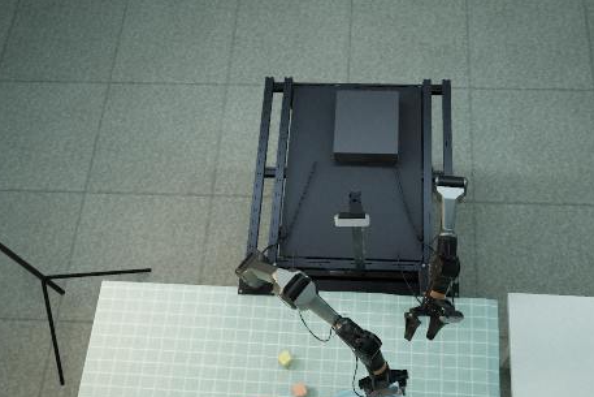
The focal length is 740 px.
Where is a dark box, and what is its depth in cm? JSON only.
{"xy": [363, 113], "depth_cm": 269.0}
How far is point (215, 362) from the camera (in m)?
2.353
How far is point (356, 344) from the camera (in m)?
2.023
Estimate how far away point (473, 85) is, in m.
3.646
